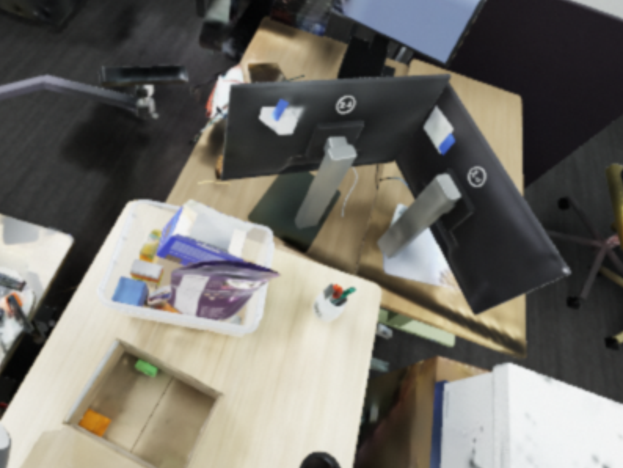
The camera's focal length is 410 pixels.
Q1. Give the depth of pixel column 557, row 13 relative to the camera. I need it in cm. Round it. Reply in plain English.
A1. Roughly 151cm from the viewpoint.

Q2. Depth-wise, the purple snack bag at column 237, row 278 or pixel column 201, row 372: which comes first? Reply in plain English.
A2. Going with the purple snack bag at column 237, row 278.

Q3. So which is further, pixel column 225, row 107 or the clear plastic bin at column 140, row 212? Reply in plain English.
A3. It's pixel column 225, row 107.

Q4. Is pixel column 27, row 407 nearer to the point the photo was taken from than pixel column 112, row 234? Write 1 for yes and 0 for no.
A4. 1

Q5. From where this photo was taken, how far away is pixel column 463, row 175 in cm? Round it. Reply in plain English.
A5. 101cm from the camera.

